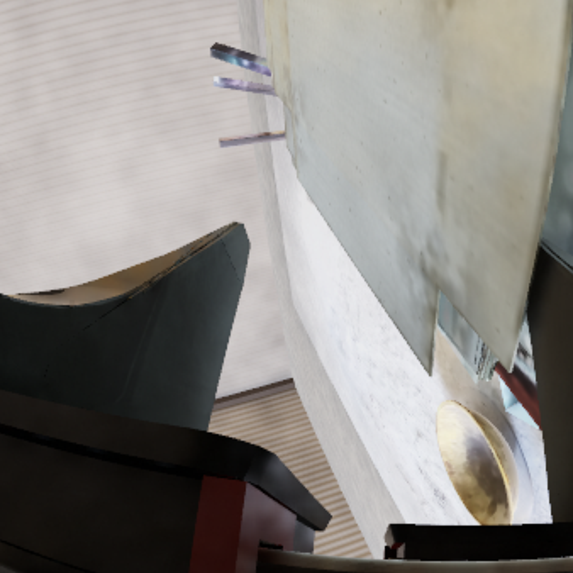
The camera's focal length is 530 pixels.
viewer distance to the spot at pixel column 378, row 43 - 170 mm
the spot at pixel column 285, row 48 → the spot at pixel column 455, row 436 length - 1429 mm
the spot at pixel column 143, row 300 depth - 97 mm
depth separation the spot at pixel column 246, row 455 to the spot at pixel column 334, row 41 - 181 mm
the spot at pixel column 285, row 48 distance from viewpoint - 297 mm
